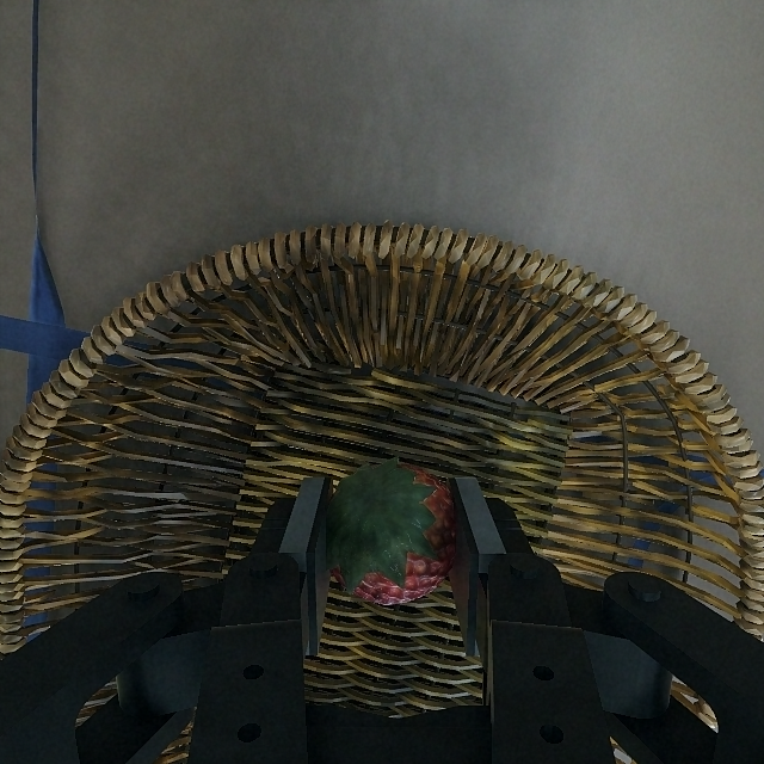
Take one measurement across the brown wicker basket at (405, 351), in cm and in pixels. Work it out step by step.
True size ≈ 17.5 cm
Opposite edges: (6, 444), (739, 426)
Size in the image = √((739 − 6)² + (444 − 426)²) = 733 px
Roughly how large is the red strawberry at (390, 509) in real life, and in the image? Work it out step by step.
True size ≈ 3.1 cm
Opposite edges: (390, 458), (390, 605)
Size in the image = 605 − 458 = 147 px
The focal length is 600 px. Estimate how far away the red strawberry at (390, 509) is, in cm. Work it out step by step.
Depth = focal length × true size ÷ size in the image = 600 × 3.1 ÷ 147 = 12.7 cm
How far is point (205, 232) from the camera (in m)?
0.172
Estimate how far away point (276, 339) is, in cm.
16.1
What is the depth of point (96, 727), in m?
0.095
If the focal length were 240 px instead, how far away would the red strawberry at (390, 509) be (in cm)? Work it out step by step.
Depth = focal length × true size ÷ size in the image = 240 × 3.1 ÷ 147 = 5.1 cm
